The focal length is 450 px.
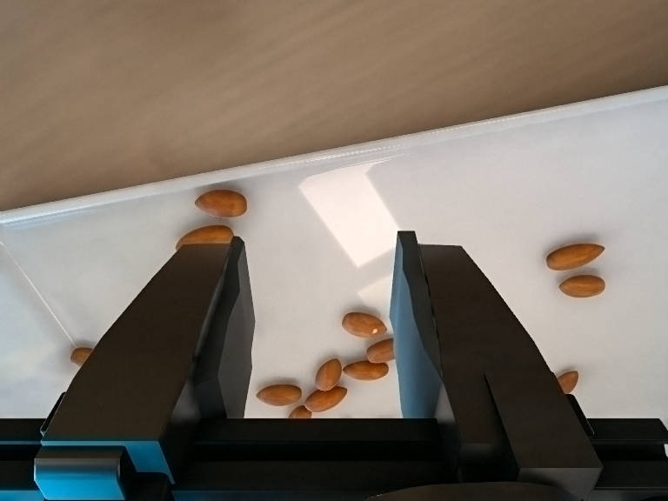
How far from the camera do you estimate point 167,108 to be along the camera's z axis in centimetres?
13.9

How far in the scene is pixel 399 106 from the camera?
147 mm

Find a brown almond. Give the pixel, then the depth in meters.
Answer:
(286, 396), 0.210 meters

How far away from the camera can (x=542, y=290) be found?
0.199 meters

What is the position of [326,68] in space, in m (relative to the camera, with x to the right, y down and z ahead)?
(-0.002, -0.056, 0.137)

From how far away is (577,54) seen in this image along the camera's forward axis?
0.143 m

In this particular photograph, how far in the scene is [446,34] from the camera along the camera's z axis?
136 millimetres

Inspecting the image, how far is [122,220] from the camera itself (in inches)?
6.16

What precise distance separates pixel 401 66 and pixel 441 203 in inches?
2.06

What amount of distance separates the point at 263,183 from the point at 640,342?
207 millimetres

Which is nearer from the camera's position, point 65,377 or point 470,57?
point 470,57

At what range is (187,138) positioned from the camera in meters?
0.145

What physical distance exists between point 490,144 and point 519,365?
0.111 meters

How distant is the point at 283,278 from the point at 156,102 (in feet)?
0.257

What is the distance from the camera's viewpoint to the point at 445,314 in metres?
0.070

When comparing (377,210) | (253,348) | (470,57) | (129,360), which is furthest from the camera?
(253,348)

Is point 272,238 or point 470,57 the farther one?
point 272,238

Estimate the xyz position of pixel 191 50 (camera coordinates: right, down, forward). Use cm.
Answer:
(-4.2, -5.8, 13.1)
